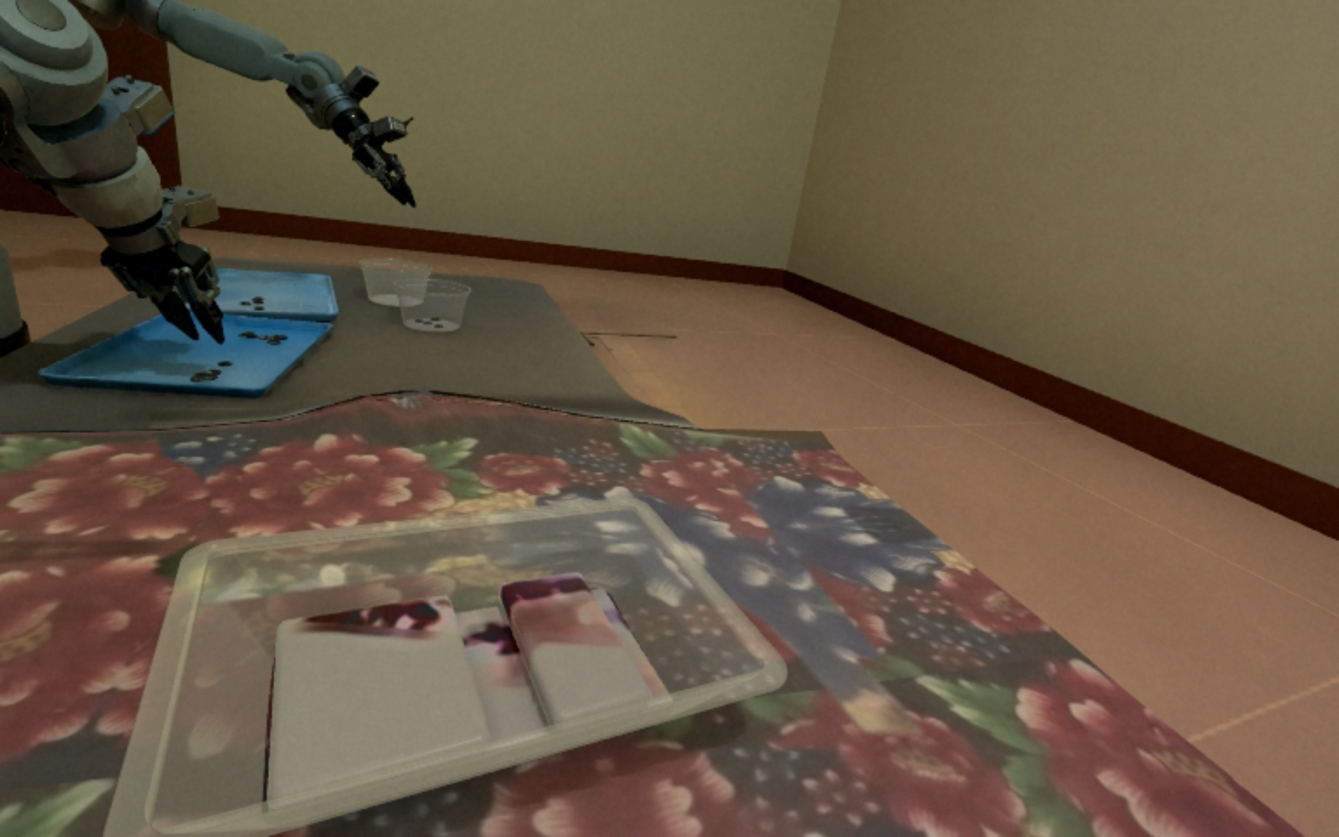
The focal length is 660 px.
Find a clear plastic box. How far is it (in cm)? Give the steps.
Position in the image: (215, 714)
Endpoints: (141, 698), (761, 634)
Size in pixels = sqrt((761 - 141)^2 + (698 - 634)^2) = 623 px
Physical size: about 29.1 cm
Distance from the camera = focal length * physical size / size in pixels = 660 * 29.1 / 623 = 30.8 cm
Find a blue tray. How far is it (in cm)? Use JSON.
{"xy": [164, 363], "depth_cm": 74.9}
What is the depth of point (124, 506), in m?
0.484
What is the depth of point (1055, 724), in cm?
41.5
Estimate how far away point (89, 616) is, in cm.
38.2
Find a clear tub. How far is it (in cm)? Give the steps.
Position in the image: (422, 300)
Endpoints: (399, 304), (465, 304)
Size in pixels = 465 - 399 = 66 px
Physical size: about 9.8 cm
Distance from the camera = focal length * physical size / size in pixels = 660 * 9.8 / 66 = 98.0 cm
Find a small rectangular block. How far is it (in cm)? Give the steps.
Position in the image: (591, 654)
Endpoints: (524, 662), (611, 627)
Size in pixels = sqrt((611 - 524)^2 + (662 - 627)^2) = 94 px
Physical size: about 5.7 cm
Distance from the camera = focal length * physical size / size in pixels = 660 * 5.7 / 94 = 40.0 cm
